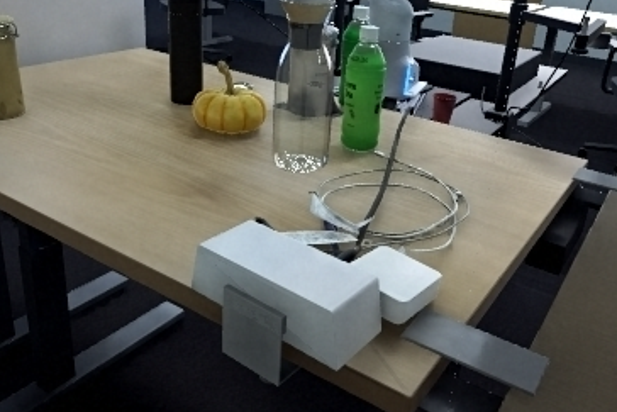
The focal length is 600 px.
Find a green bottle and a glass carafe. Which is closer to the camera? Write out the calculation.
Green bottle: pixel (366, 53), depth: about 96.8 cm
Glass carafe: pixel (312, 66), depth: about 85.6 cm
Compare the depths: 85.6 < 96.8
Closer: glass carafe
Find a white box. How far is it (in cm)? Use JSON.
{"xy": [278, 290], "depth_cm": 54.1}
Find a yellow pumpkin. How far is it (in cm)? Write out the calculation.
Position in the image: (211, 114)
Endpoints: (207, 89), (251, 130)
Size in pixels = sqrt((251 - 207)^2 + (130 - 89)^2) = 60 px
Real size: about 10.7 cm
Depth = focal length * real size / size in pixels = 600 * 10.7 / 60 = 107.0 cm
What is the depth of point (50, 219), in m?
0.733
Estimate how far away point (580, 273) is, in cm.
71.2
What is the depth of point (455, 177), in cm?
95.9
